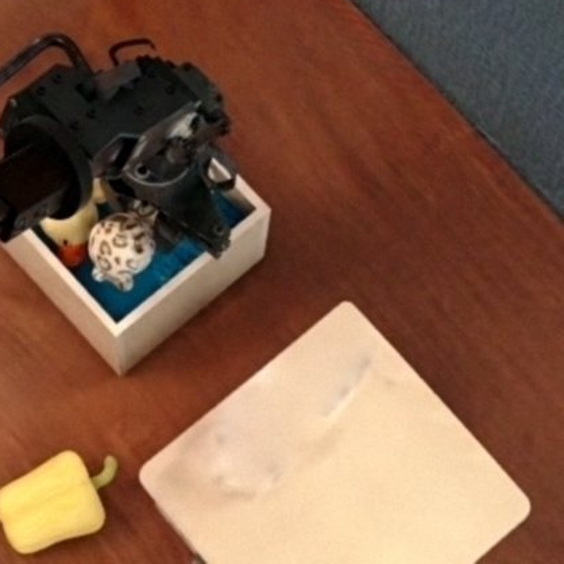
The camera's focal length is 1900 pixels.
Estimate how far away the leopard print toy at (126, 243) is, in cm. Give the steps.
Physical span ≈ 3.6 cm
Edge pixels: (92, 230), (153, 254)
Apparent span = √((153 - 92)² + (254 - 230)²) = 66 px
Distance = focal length × physical span / apparent span = 1900 × 3.6 / 66 = 103.6 cm
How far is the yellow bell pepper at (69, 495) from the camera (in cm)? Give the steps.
Physical span ≈ 6.9 cm
Edge pixels: (2, 527), (113, 475)
Apparent span = √((113 - 2)² + (527 - 475)²) = 123 px
Distance = focal length × physical span / apparent span = 1900 × 6.9 / 123 = 106.6 cm
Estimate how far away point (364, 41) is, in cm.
119.1
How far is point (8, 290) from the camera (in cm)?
114.3
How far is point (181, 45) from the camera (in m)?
1.192
